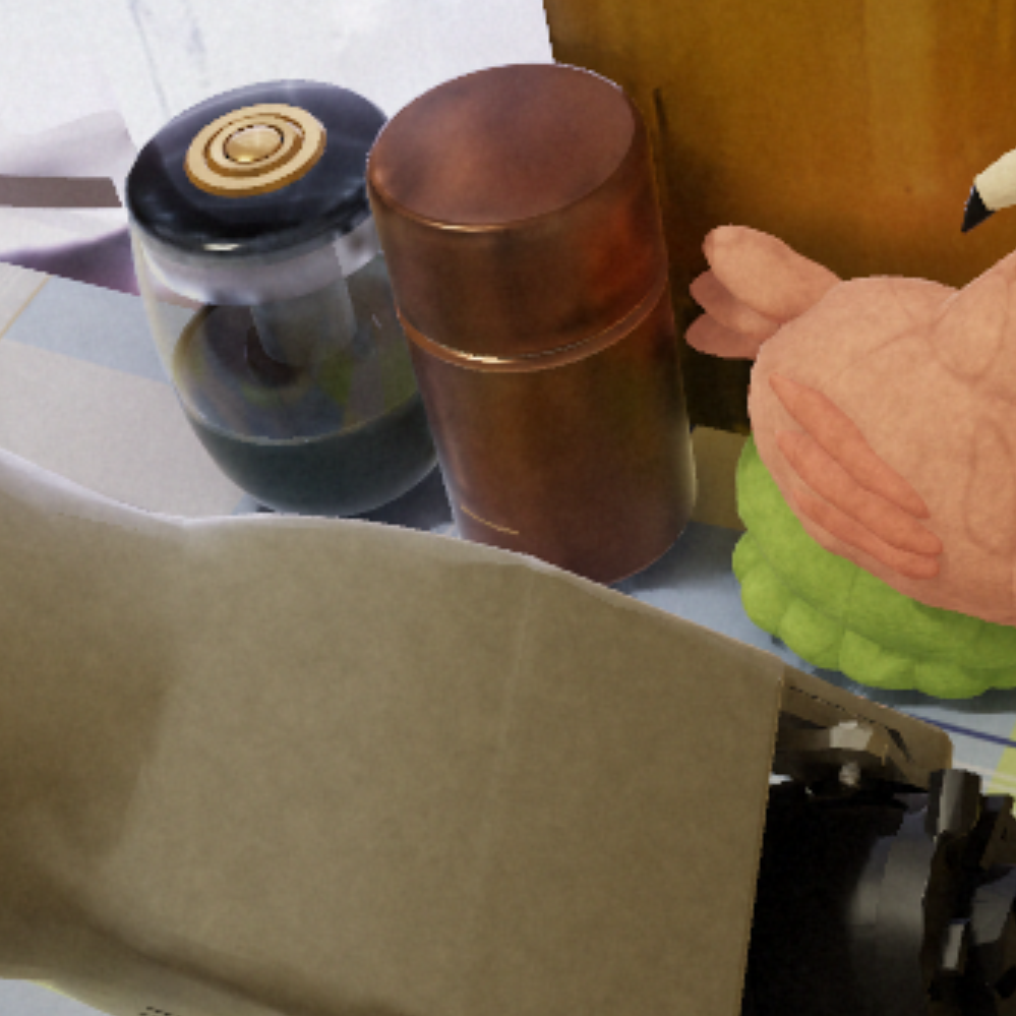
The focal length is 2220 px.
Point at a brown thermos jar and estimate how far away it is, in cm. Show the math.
Position in the image: (617, 450)
Edge pixels: (436, 456), (686, 408)
Apparent size = sqrt((686 - 436)^2 + (456 - 408)^2) = 255 px
Physical size: about 10.2 cm
Distance = focal length * physical size / apparent size = 2220 * 10.2 / 255 = 88.8 cm
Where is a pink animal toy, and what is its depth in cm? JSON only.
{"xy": [968, 453], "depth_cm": 76.6}
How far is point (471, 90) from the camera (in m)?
0.841
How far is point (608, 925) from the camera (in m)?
0.390
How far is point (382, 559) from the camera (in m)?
0.388
